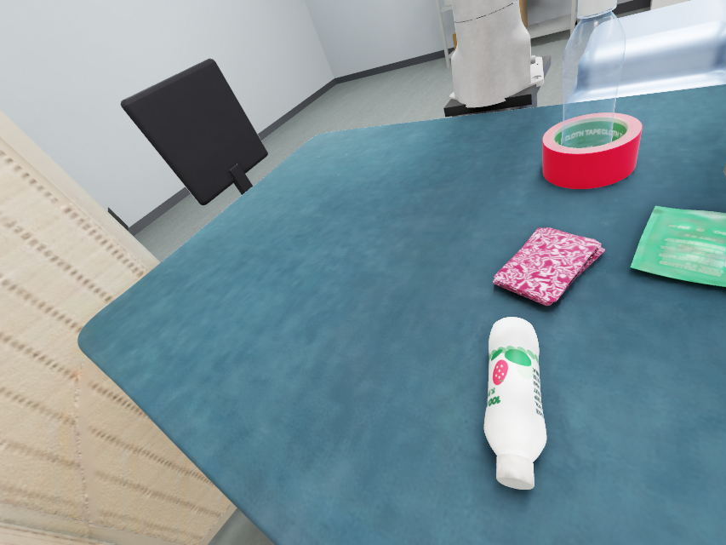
Given 4.4 in, is the small white bottle seen at (515, 371) nearer the camera than that?
Answer:
no
Is distance camera to the clear bottle seen at (596, 43) smaller than 20 in?
Answer:
yes
Depth estimate for the green packet seen at (701, 250), please.
Answer:
Looking through the camera, the green packet seen at (701, 250) is about 10.4 in away.
In this photo, does the red tape roll seen at (568, 171) lie less than 30 in from the point the shot was taken from?
Answer:
yes
